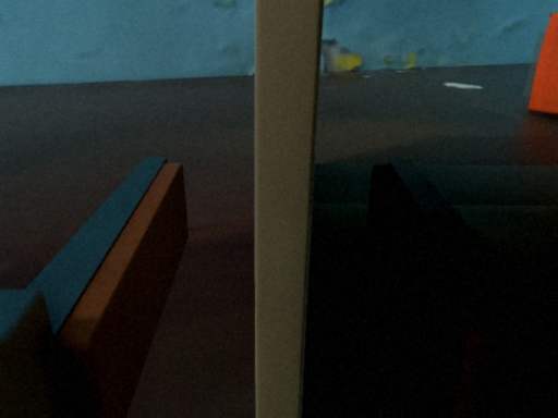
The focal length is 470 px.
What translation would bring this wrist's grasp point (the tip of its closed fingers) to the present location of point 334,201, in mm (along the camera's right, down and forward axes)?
(22, -1, 99)

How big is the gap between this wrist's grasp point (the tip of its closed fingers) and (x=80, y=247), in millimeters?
39

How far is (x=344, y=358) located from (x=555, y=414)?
0.251 ft

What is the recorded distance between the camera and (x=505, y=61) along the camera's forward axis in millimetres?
521

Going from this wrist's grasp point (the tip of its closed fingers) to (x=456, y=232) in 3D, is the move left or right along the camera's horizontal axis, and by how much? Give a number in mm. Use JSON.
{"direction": "right", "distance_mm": 23}

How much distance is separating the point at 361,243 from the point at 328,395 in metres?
0.067

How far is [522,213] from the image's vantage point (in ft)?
0.581

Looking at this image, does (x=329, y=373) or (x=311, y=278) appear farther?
(x=311, y=278)

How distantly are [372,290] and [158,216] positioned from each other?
0.269ft

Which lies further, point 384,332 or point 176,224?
point 384,332

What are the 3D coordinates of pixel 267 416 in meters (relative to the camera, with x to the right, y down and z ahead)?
(-0.001, 0.012, 0.027)

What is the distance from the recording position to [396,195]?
0.233 ft

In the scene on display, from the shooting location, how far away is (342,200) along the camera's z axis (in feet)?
0.612

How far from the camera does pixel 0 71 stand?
1.297 feet

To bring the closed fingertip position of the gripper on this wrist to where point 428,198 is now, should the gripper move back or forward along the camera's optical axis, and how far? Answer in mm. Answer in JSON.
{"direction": "back", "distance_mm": 18}

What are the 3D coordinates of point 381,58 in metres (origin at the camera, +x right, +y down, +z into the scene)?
(0.105, -0.153, 0.481)

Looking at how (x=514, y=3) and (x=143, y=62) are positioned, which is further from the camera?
(x=514, y=3)

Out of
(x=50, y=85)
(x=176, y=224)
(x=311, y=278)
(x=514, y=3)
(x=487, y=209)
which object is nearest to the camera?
(x=176, y=224)

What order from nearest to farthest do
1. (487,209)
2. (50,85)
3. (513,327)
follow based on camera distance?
(513,327) < (487,209) < (50,85)

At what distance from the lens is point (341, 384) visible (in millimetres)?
101

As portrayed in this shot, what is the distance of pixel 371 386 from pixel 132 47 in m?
0.391

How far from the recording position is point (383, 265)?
7.5 cm

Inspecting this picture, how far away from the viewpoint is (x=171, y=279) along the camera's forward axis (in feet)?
0.245

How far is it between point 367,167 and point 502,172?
0.060 metres

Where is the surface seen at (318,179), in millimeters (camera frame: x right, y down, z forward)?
(17, -13, 205)

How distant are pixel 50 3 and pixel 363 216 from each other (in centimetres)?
34.7

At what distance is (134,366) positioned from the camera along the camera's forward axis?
5.5cm
